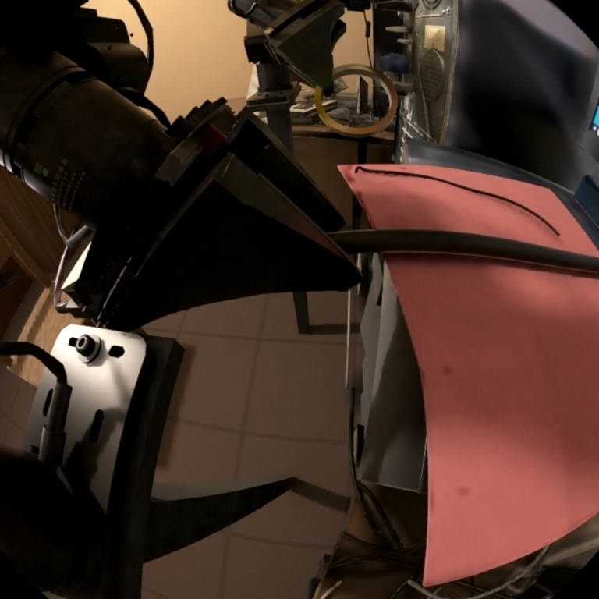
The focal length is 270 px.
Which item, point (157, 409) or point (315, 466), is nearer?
point (157, 409)

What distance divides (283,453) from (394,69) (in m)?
1.089

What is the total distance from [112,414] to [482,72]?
447 millimetres

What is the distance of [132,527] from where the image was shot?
0.063 metres

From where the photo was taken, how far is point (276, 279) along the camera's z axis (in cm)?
10.9

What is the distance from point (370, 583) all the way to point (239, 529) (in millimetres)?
799

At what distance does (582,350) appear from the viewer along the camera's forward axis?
85 millimetres

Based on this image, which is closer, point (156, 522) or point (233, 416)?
point (156, 522)

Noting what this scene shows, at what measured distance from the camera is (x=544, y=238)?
5.35 inches

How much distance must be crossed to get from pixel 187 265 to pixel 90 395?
0.248 ft

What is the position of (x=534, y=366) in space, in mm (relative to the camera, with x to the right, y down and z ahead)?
(106, 30, 86)

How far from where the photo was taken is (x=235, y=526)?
683 millimetres

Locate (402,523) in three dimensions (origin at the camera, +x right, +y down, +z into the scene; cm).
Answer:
(9.9, 21.5, 18.1)

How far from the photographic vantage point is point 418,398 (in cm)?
10.8

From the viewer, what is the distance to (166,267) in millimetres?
80

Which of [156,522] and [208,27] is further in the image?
[208,27]

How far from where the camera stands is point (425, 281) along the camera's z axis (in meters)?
0.121
